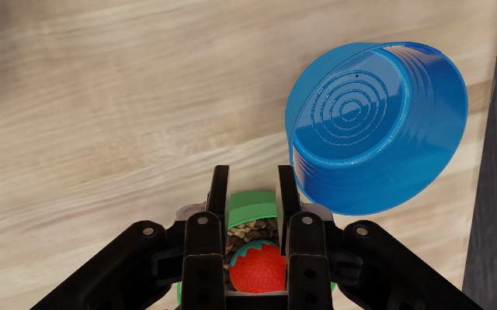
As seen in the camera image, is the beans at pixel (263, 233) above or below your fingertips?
below

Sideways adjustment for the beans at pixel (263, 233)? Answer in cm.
right: 0.9

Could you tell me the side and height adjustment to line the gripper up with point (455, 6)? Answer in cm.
right: 13.7, up: 5.3

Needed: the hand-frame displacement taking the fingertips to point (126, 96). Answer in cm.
left: 7.9, up: 0.8, forward: 8.6

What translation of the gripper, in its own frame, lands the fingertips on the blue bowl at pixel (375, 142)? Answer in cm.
right: 9.4, down: 4.3, forward: 12.1

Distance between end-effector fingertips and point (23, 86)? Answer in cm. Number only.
15.4

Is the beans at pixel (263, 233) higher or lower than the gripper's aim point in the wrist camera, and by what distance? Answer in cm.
down: 10.0

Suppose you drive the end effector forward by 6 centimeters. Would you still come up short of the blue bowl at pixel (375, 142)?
yes

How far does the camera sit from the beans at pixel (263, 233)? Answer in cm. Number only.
31.7

